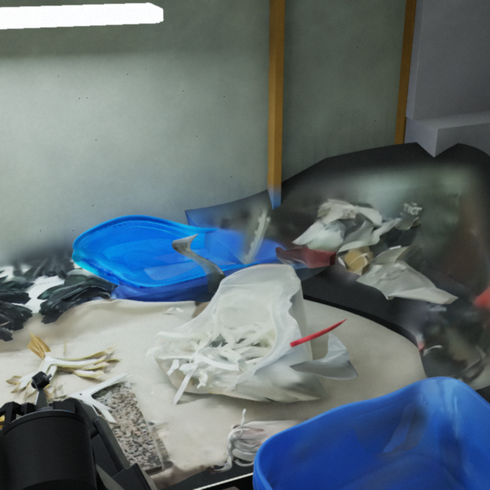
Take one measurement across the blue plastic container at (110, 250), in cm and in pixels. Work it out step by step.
True size ≈ 23.0 cm
Edges: (137, 287), (148, 215)
Apparent size = √((148 − 137)² + (287 − 215)²) = 73 px
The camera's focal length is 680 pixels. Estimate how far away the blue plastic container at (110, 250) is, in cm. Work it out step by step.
Distance = focal length × true size ÷ apparent size = 680 × 23.0 ÷ 73 = 214.2 cm
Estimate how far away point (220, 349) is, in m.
1.869
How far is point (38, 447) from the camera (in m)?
0.867
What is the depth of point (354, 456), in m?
1.601
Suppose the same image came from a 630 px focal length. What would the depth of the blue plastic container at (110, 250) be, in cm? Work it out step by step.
Distance = focal length × true size ÷ apparent size = 630 × 23.0 ÷ 73 = 198.5 cm
